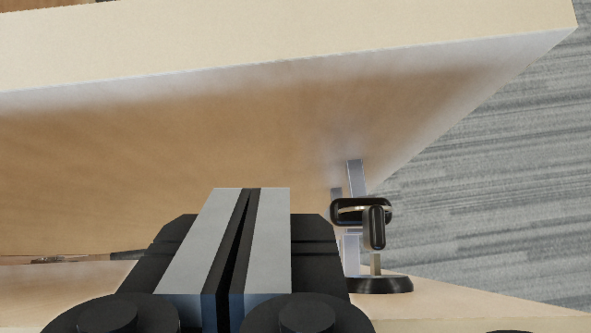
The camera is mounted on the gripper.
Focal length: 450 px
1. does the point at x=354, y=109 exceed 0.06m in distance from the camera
Yep
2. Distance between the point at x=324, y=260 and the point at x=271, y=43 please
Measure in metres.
0.051
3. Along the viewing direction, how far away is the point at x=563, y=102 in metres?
1.002
